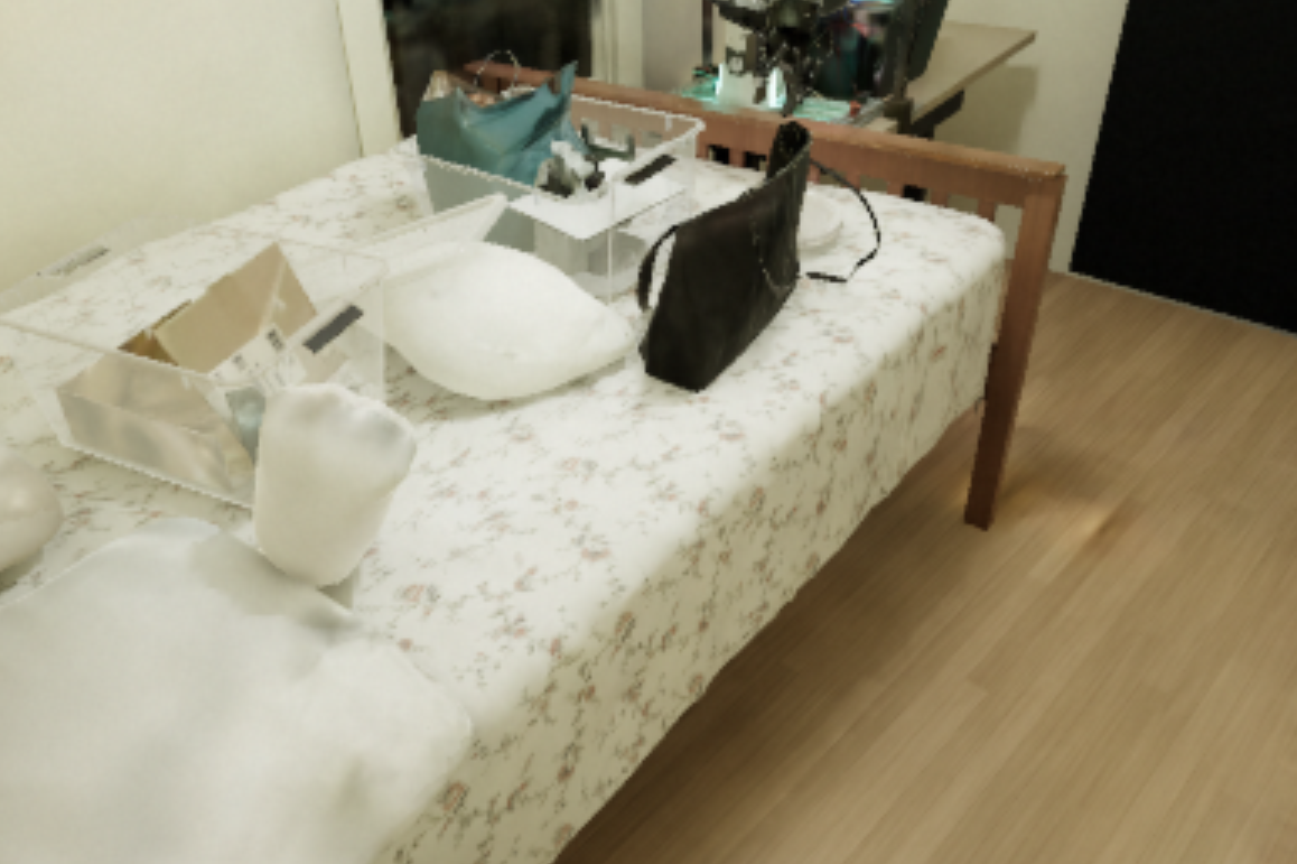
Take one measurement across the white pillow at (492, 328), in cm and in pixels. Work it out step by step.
Actual span ≈ 31.2 cm
Opposite edges: (413, 367), (577, 288)
Apparent span = √((577 - 413)² + (367 - 288)²) = 182 px
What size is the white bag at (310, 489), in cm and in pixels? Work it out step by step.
Actual span ≈ 25.1 cm
Opposite edges: (273, 564), (357, 396)
Apparent span = √((357 - 273)² + (564 - 396)²) = 188 px
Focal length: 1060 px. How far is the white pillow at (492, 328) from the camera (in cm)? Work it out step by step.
Distance = focal length · actual span / apparent span = 1060 · 31.2 / 182 = 181.7 cm
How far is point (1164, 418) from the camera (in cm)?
287.1
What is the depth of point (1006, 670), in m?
2.19
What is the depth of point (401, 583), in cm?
140.3
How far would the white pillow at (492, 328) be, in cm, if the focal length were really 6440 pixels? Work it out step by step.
Distance = focal length · actual span / apparent span = 6440 · 31.2 / 182 = 1104.0 cm
